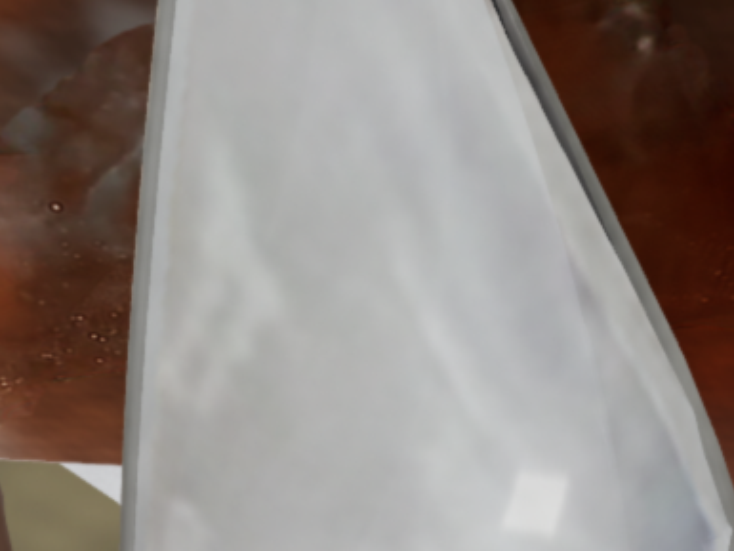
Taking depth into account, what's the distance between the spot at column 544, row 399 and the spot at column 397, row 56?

34mm

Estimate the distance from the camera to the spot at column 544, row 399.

127mm

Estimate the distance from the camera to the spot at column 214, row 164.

125mm

